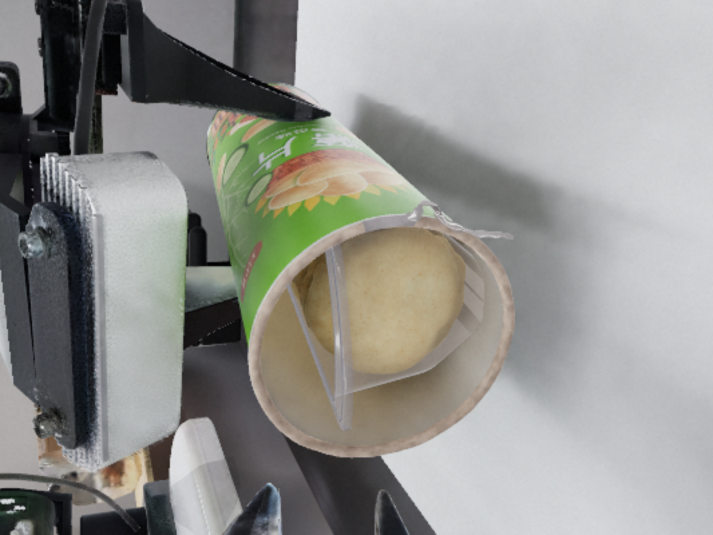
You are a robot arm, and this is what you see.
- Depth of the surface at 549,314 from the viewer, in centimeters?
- around 19.5 centimeters
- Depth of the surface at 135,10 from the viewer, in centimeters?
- around 17.5 centimeters
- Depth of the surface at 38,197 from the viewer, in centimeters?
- around 18.5 centimeters
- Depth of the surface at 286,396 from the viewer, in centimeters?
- around 17.5 centimeters
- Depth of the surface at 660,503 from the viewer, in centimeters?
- around 15.9 centimeters
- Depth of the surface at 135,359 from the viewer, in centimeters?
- around 14.7 centimeters
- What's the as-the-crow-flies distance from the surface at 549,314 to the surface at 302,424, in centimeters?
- around 8.4 centimeters
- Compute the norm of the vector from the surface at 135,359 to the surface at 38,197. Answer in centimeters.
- around 7.0 centimeters
